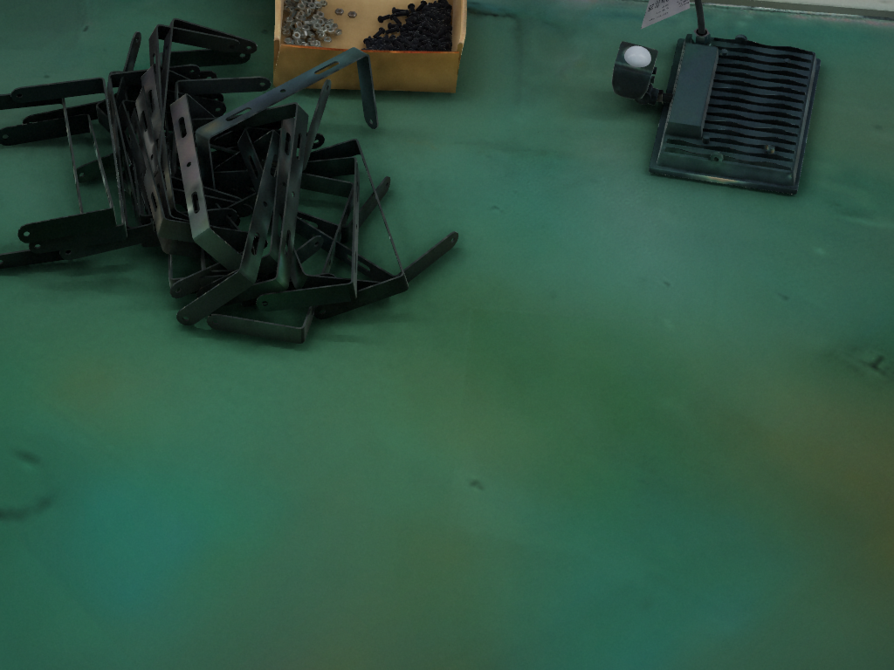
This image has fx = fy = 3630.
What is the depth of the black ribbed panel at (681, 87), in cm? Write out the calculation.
Real size ≈ 17.9 cm
Opposite edges: (612, 75), (811, 110)
Apparent size = √((811 − 612)² + (110 − 75)²) = 202 px
Distance = focal length × real size / apparent size = 3630 × 17.9 / 202 = 321.7 cm
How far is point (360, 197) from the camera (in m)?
3.07
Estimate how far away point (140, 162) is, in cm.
302.5
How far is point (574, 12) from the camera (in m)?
3.26
